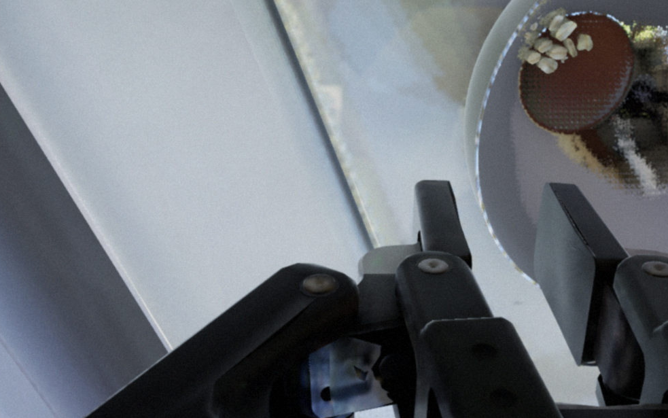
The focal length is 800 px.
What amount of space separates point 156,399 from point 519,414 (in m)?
0.042

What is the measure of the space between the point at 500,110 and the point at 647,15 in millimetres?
60

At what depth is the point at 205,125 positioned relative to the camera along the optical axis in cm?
26.7

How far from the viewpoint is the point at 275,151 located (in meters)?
0.277

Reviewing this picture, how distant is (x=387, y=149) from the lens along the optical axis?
28.5 cm

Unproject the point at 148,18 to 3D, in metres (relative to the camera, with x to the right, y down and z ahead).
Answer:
(-0.058, -0.059, 0.248)

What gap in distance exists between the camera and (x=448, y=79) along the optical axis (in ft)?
0.912

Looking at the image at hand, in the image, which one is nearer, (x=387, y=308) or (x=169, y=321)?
(x=387, y=308)

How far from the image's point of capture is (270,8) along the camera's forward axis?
0.261 metres

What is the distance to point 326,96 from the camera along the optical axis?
272 mm

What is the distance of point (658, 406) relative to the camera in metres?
0.099

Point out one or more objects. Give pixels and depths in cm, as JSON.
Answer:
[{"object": "oats", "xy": [550, 66], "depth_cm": 28.1}]

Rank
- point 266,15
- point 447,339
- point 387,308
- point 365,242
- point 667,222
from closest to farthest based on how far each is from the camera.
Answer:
point 447,339 → point 387,308 → point 266,15 → point 667,222 → point 365,242

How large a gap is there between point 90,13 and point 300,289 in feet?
0.524

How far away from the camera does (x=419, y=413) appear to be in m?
0.107

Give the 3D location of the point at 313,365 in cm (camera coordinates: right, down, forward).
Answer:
(-0.3, 2.3, 11.8)

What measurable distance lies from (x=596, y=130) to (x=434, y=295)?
0.201m

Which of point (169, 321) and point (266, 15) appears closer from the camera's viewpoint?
point (266, 15)
